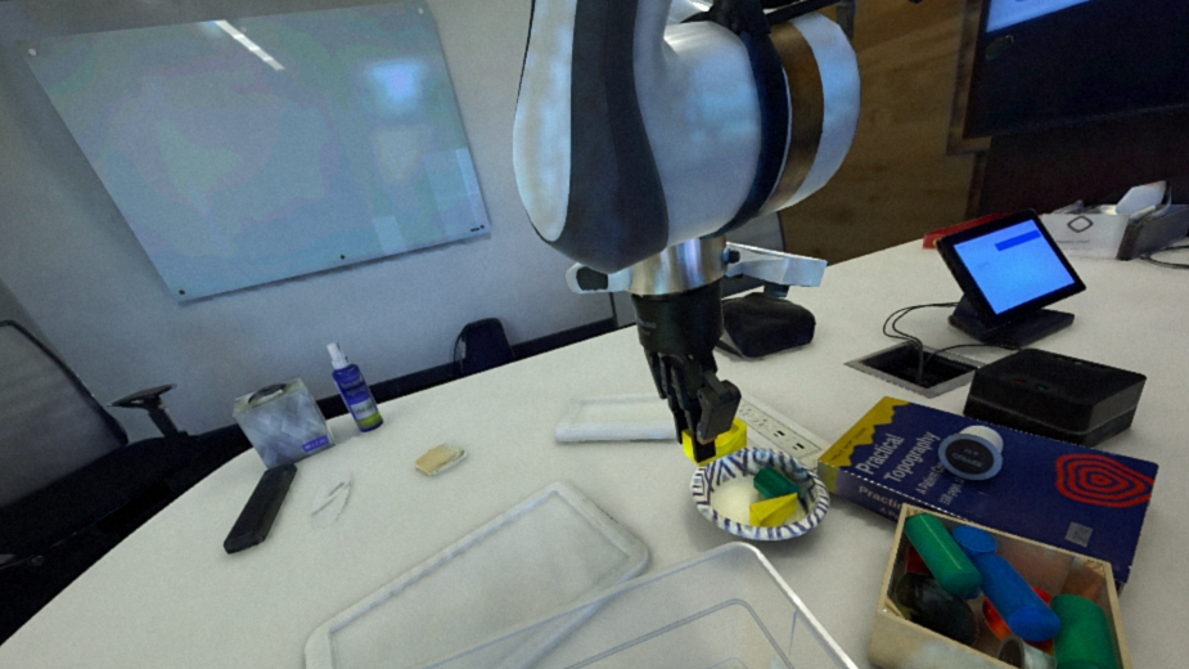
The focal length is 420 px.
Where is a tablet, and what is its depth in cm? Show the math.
Pixel: (995, 297)
Edges: (989, 221), (1028, 344)
Span in pixels = sqrt((1028 - 989)**2 + (344 - 221)**2) = 129 px
Physical span ~ 23.4 cm
Depth = focal length * physical span / span in pixels = 420 * 23.4 / 129 = 76.2 cm
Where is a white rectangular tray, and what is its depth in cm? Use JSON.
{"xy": [639, 418], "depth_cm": 70.5}
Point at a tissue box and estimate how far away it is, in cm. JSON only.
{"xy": [271, 423], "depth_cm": 77.3}
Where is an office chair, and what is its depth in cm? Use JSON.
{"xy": [26, 522], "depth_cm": 120.2}
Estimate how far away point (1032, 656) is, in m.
0.291
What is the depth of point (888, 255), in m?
1.342
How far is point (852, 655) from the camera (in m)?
0.355
